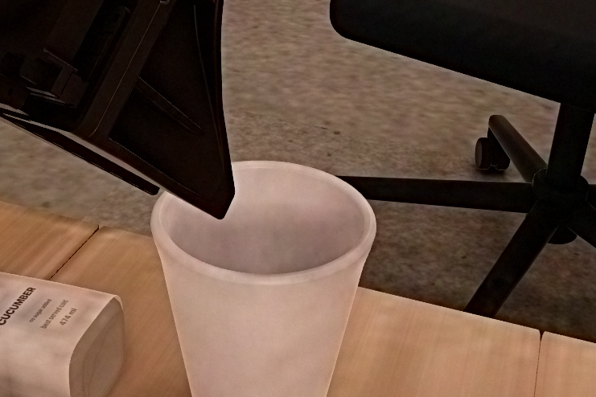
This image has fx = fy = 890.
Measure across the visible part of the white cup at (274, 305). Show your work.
Actual size ≈ 8.7 cm
Edge pixels: (176, 329), (357, 286)
Apparent size = √((357 - 176)² + (329 - 286)²) = 186 px
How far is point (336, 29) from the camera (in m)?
1.081
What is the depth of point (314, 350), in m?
0.408
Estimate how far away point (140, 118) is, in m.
0.297
